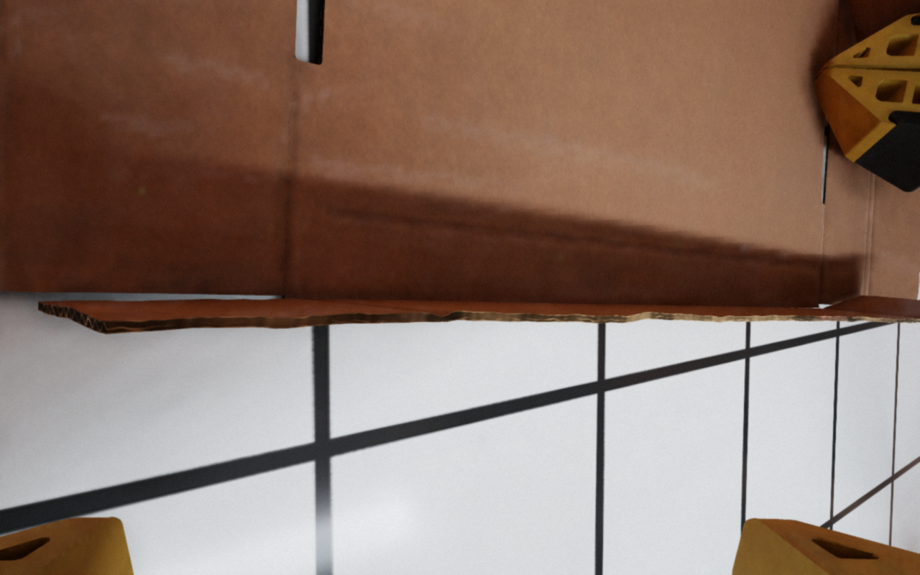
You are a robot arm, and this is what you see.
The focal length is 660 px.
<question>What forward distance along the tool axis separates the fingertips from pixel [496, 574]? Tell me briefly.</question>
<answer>Roughly 2.5 inches.</answer>
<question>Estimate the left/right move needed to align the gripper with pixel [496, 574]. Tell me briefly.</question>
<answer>0.6 inches to the right, more or less.</answer>
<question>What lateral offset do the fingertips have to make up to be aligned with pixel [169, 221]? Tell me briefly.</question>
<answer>Probably 1.9 inches to the left.</answer>
